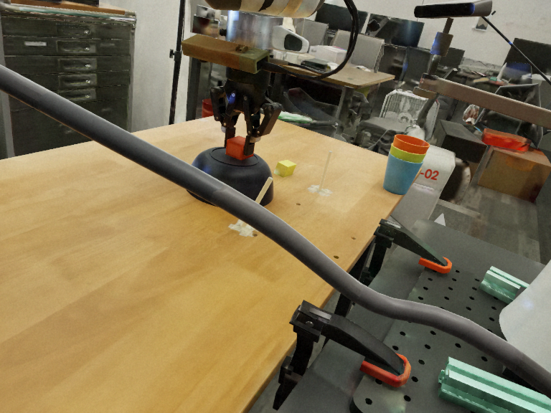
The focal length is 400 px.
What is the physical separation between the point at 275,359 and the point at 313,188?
47.5 cm

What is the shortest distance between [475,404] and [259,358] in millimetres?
200

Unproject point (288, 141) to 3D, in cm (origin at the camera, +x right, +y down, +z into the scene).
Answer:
(3.5, -17.9, 110.9)

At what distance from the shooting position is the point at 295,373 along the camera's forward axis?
0.398 m

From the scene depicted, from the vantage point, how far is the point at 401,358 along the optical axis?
0.349 m

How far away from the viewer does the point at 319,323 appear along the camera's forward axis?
0.356m

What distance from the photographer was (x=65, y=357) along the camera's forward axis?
371 millimetres

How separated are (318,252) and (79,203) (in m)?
0.619

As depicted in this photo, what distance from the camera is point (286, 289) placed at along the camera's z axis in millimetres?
525

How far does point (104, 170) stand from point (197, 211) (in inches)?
8.19

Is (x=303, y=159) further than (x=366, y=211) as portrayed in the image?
Yes

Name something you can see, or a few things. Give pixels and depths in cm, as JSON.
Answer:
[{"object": "red cube block", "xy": [232, 150], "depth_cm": 71.4}, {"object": "yellow cup", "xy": [416, 159], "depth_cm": 86.0}, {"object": "blue cup", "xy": [394, 171], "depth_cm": 88.3}, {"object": "orange cup", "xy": [400, 142], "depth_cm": 85.8}, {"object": "yellow cube block", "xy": [288, 169], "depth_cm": 86.0}]

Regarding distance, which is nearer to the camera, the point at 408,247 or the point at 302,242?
the point at 302,242

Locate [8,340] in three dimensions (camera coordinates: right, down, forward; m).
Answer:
(-0.250, 0.125, 0.376)

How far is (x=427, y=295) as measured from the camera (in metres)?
0.473

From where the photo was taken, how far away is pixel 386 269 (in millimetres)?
531

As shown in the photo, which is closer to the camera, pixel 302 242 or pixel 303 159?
pixel 302 242

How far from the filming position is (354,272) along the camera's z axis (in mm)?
1244
